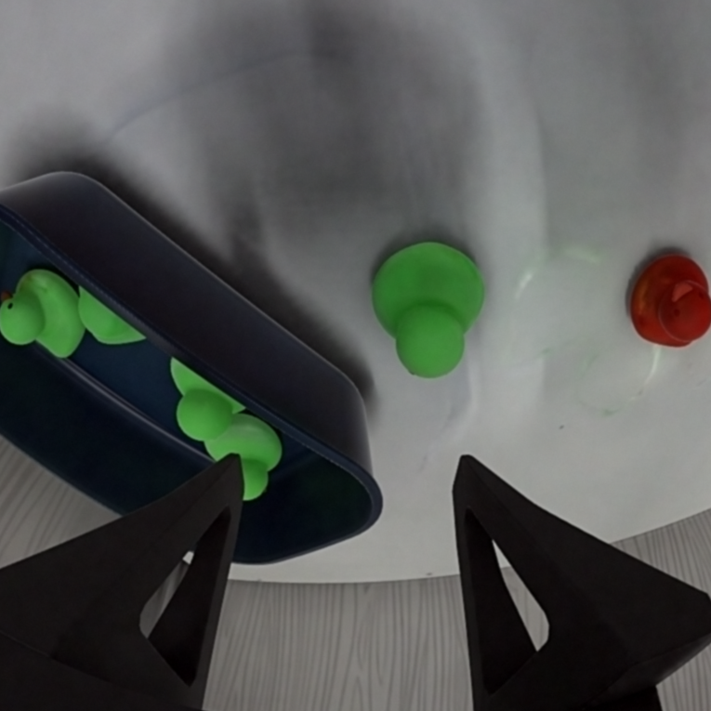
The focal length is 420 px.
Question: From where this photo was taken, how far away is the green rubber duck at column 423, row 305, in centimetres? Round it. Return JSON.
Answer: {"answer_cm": 16}

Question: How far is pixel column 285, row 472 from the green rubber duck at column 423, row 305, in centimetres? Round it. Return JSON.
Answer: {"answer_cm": 16}

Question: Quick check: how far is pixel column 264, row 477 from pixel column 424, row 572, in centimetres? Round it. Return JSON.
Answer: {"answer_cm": 28}

